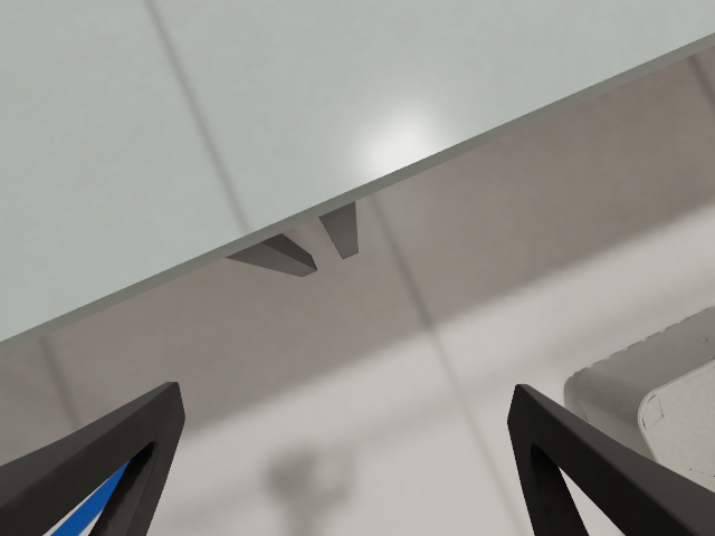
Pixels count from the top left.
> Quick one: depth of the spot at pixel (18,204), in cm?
18 centimetres
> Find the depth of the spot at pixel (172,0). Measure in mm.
187 millimetres
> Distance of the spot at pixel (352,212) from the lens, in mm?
447 millimetres
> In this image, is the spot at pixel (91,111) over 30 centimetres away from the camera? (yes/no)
no
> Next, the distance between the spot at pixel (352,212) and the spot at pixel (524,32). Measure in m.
0.28 metres
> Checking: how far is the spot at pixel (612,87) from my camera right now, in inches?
8 inches
